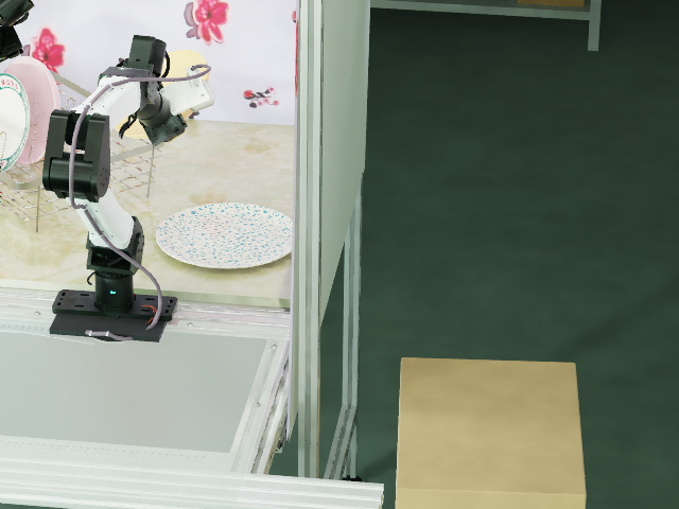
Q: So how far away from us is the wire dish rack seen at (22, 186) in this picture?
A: Depth: 4.51 m.
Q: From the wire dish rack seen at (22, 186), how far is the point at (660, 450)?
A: The distance is about 1.63 m.
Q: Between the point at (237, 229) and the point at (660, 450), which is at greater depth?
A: My answer is the point at (660, 450).
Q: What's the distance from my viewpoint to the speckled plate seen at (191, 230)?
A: Around 4.59 m.
